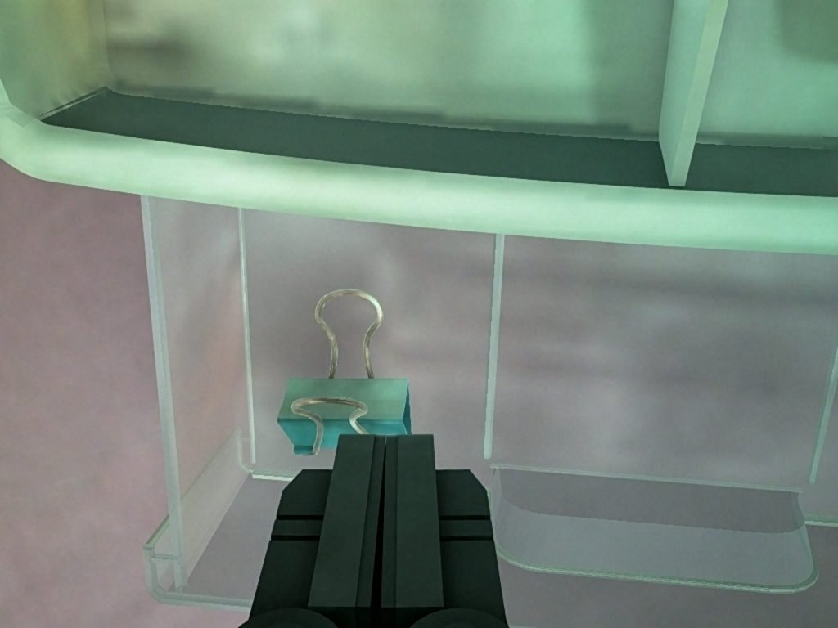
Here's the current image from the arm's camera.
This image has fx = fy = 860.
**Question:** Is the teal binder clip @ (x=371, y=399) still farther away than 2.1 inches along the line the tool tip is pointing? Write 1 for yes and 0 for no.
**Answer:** 1

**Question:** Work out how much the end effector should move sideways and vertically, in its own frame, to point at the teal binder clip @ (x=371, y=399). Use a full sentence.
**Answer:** In the gripper frame, pointing the fingers straight at the teal binder clip @ (x=371, y=399) calls for a shift of 0.3 inches left and 0.9 inches down.

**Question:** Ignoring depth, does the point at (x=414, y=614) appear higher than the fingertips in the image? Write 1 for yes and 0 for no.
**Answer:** 0.

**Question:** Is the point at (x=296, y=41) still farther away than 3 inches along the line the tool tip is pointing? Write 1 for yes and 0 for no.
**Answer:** 0

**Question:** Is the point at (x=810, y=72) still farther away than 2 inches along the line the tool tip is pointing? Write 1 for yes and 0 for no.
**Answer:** 0

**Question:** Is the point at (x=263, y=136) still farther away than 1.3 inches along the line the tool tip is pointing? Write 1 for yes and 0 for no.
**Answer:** 0

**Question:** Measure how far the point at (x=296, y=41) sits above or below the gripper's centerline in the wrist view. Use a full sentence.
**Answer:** The up/down move of the end effector in its own frame that lines it up with the point at (x=296, y=41) is 2.4 inches up.

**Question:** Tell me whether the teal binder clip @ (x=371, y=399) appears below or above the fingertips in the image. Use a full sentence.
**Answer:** In the image, the teal binder clip @ (x=371, y=399) is above the fingertips.

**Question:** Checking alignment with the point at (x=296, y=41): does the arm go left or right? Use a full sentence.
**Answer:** Compared with the jaws, the point at (x=296, y=41) is off to the left.

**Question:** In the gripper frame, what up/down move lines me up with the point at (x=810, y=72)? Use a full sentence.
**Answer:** In the gripper's own frame, the vertical correction needed to align with the point at (x=810, y=72) is 2.3 inches up.

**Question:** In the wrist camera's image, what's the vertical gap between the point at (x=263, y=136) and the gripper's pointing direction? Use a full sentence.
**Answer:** In the gripper frame, the vertical correction needed to align with the point at (x=263, y=136) is 2.0 inches up.

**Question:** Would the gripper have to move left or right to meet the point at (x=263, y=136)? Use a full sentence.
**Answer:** To bring the tool in line with the point at (x=263, y=136), nudge it left.

